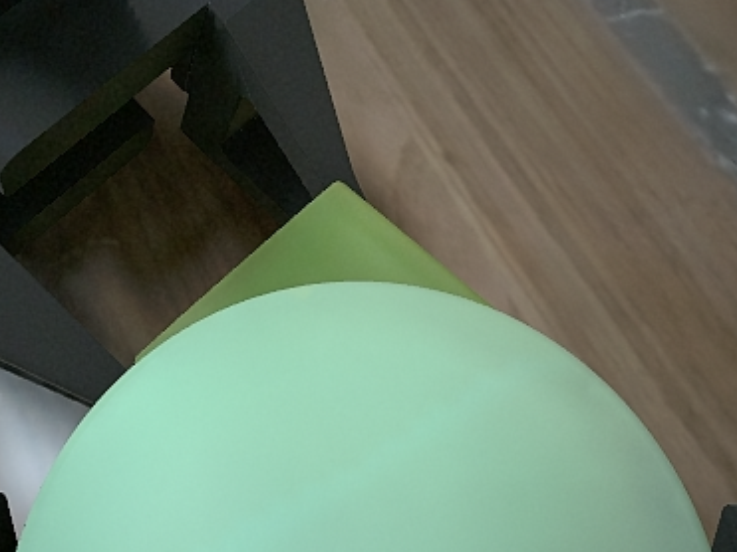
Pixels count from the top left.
Identify whichever of the spot at 513,491 and the spot at 88,175 lies farther from the camera.
=> the spot at 88,175
The spot at 684,505 or the spot at 686,58, farther from camera?
=> the spot at 686,58
For this photo, is the spot at 557,533 or the spot at 169,330 closer to the camera?
=> the spot at 557,533
How much distance separates the camera from the spot at 362,308?
=> 10.0 cm
So how far is the spot at 557,533 from the spot at 88,175?
=> 15.4 cm
